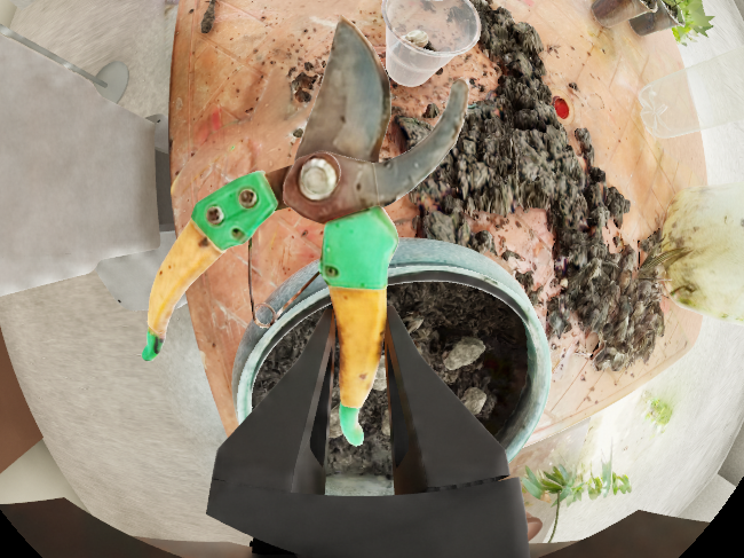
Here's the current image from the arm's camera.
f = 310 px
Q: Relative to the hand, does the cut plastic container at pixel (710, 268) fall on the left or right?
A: right
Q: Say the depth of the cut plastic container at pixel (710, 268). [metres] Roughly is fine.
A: about 0.20 m
